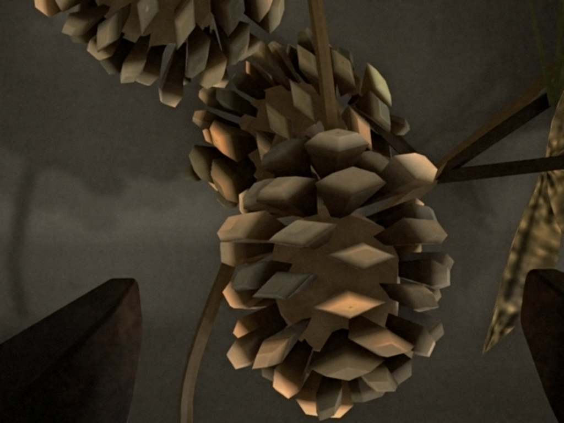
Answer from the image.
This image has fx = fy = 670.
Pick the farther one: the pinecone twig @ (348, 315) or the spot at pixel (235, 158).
The farther one is the spot at pixel (235, 158).
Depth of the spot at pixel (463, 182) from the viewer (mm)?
I'd say 199 mm.
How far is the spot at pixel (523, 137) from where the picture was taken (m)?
The camera is 0.197 m from the spot at pixel (523, 137).
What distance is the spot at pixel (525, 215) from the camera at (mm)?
That's 171 mm.
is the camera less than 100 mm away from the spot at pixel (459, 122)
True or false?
false
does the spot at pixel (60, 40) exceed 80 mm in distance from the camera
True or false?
true
